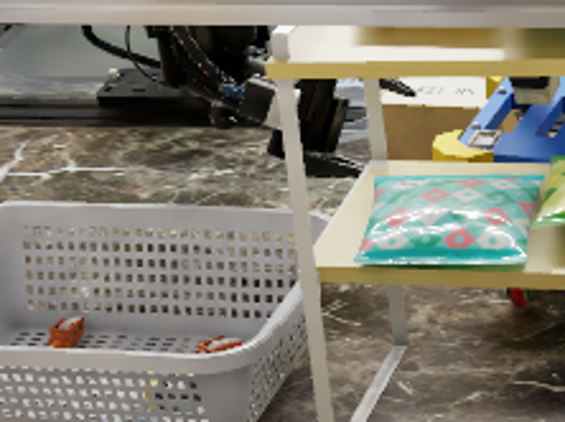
Depth of the light grey plastic basket at [235, 374] from the viewer in m? Use a full sentence. -> The distance from the camera to the light grey plastic basket at [235, 374] comes out to 2.05 m.
Depth of the teal candy bag at [418, 214] from the viewer in m? Use a full sentence. -> The distance from the camera to the teal candy bag at [418, 214] comes out to 2.01 m.
Depth of the point at [24, 163] from the viewer in m? Use a full sentence. -> The distance from the camera to the point at [24, 163] comes out to 2.71 m.
